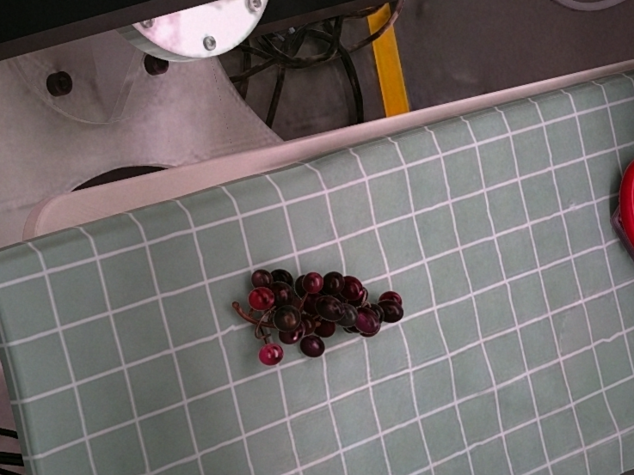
I'd like the distance from the camera to point (536, 400). Give it in metres. Answer: 1.97
How much distance lies between point (366, 399) and point (550, 132), point to point, in metres? Answer: 0.34
How far are point (420, 260) and point (411, 184) from each other, in metres? Answer: 0.06
Quick check: how far is point (536, 400) from point (9, 472), in metres? Answer: 0.72
Tell me how far into the scene point (9, 472) sits, measured from the camera. Give it in metres. Answer: 2.47
